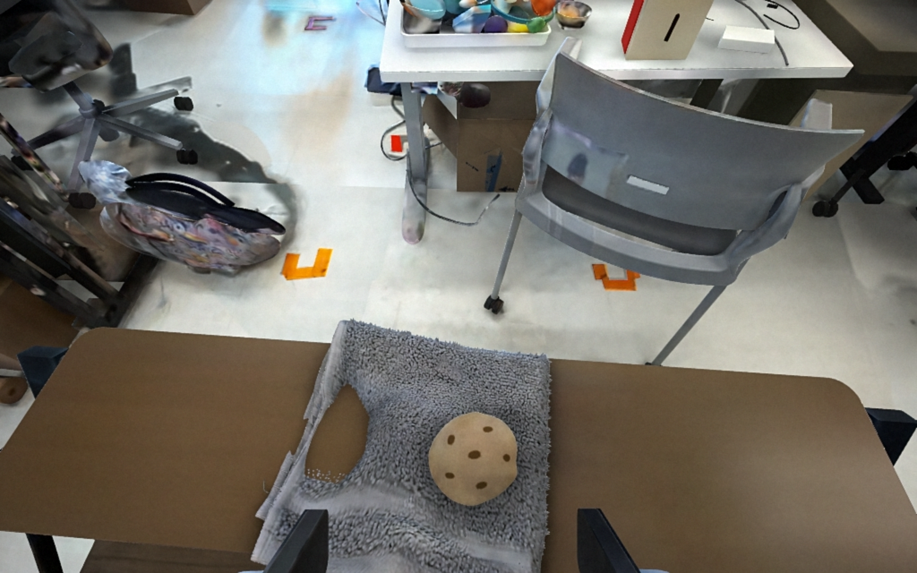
<question>How much more forward travel do the fingers need to be level with the beige toy at pixel <470, 460>? In cm, please. Just the number.</question>
<answer>8.1</answer>
<question>How far from the camera would you say point <847, 571> is? In cm, please. Just the number.</question>
<answer>25.0</answer>
<question>By how much, and which way, is point <232, 507> off to the side of the gripper? In cm, please. Just the number. Use signs: + is right.</question>
<answer>-14.7</answer>
<question>20 cm forward along the gripper axis — would that still leave it short of point <232, 507>? Return a boolean.</question>
<answer>False</answer>
<question>Aligning with point <847, 571>. Lateral correction? Vertical correction? In cm, please. Just the number. Count right and down as positive.</question>
<answer>(24.2, 9.0)</answer>
<question>How big is the sideways gap from the hand to the beige toy at pixel <470, 460>, and which way? In cm, please. Just the number. Use signs: + is right.</question>
<answer>0.9</answer>
